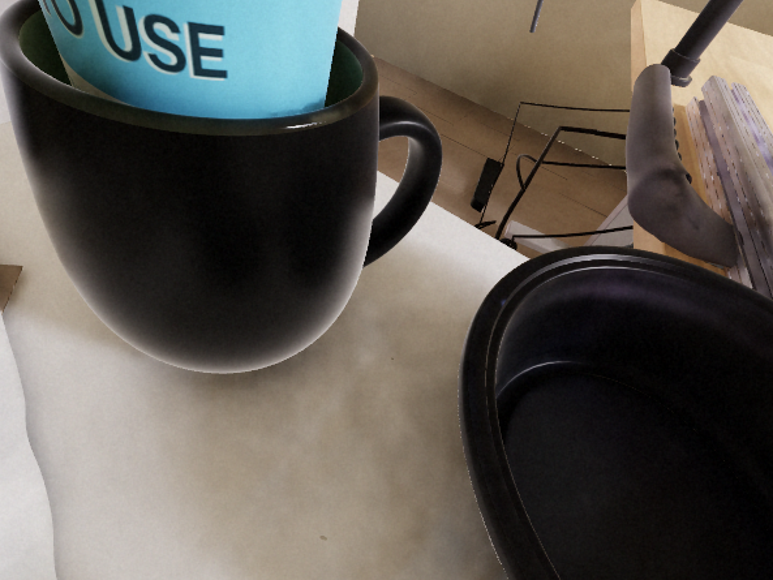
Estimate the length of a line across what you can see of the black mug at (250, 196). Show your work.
Actual size ≈ 13.4 cm
Edge pixels: (25, 171), (422, 216)
Size in pixels = √((422 - 25)² + (216 - 171)²) = 400 px
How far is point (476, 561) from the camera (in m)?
0.14
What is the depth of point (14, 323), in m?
0.16
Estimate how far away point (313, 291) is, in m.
0.11
